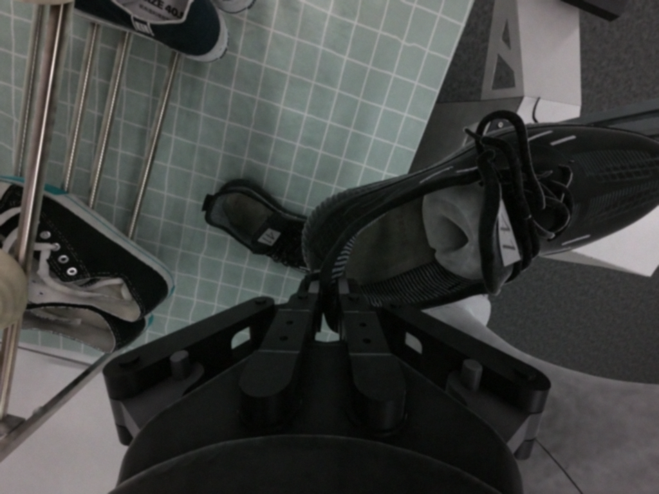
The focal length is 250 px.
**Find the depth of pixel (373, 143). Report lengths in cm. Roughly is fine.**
42

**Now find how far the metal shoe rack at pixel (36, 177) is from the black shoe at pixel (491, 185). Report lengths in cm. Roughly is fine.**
34

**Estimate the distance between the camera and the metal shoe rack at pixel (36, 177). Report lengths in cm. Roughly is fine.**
22

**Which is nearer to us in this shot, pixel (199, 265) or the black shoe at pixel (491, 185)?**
black shoe at pixel (491, 185)

